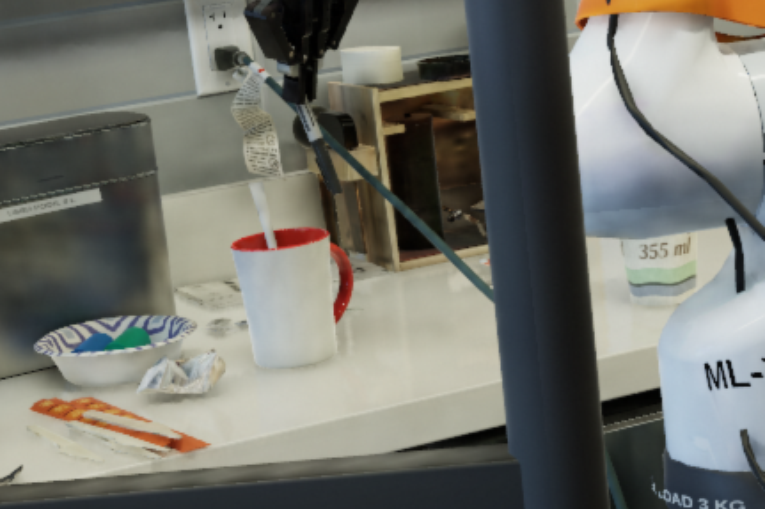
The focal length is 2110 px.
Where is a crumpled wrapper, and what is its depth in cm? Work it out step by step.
Pixel: (171, 380)
Edge pixels: (140, 382), (225, 367)
Size in the image = sqrt((225 - 140)^2 + (382 - 367)^2) = 86 px
Physical size ≈ 7.7 cm
Depth = focal length * physical size / size in the image = 2110 * 7.7 / 86 = 188.9 cm
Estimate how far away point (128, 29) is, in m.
2.248
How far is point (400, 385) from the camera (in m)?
1.788
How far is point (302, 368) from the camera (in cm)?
188.8
